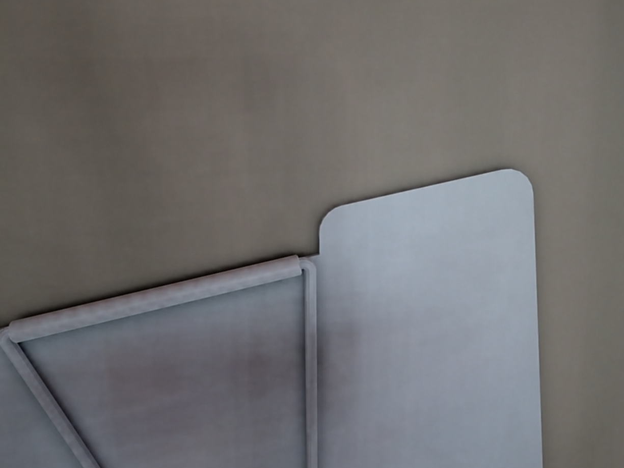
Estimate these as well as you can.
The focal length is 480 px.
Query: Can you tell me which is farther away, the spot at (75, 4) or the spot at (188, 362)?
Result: spot at (188, 362)
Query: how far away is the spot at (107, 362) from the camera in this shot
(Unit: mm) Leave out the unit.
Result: 127
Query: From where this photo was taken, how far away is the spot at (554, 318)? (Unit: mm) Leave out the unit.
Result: 152
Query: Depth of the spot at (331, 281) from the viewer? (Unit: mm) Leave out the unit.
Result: 132
